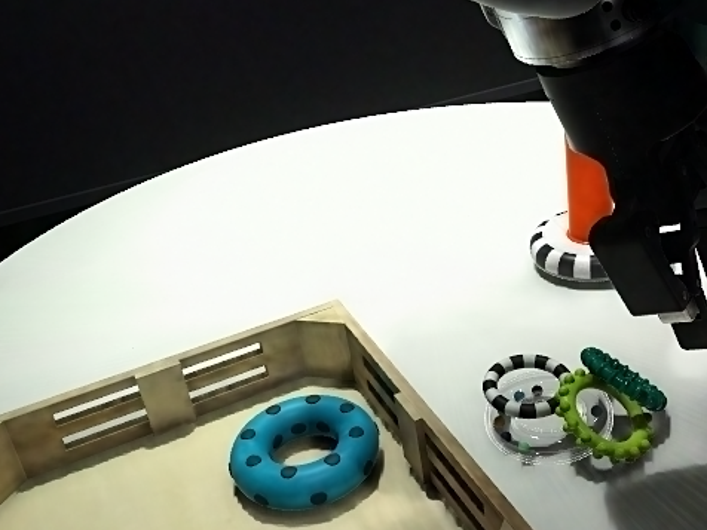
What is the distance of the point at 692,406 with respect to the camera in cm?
61.7

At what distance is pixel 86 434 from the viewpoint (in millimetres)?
701

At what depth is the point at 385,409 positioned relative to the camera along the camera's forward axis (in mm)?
647

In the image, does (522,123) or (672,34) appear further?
(522,123)

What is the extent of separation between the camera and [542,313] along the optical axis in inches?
29.22

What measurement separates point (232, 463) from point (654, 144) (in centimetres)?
32.8

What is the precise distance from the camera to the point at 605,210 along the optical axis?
76.5 cm

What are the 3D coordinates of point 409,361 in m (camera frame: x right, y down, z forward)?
(0.042, 0.073, 0.715)

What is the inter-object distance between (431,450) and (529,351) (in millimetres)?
162

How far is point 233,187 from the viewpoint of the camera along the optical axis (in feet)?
3.477

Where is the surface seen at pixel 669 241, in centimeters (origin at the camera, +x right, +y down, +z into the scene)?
(15.8, -1.2, 46.4)

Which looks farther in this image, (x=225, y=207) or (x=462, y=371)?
(x=225, y=207)

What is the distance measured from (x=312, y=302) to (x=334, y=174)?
0.887 feet

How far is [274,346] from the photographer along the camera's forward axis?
0.693 metres

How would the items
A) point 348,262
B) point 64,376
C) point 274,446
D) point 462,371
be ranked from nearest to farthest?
point 274,446
point 462,371
point 64,376
point 348,262

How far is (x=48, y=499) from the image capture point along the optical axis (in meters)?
0.639

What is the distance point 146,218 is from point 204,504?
0.474 metres
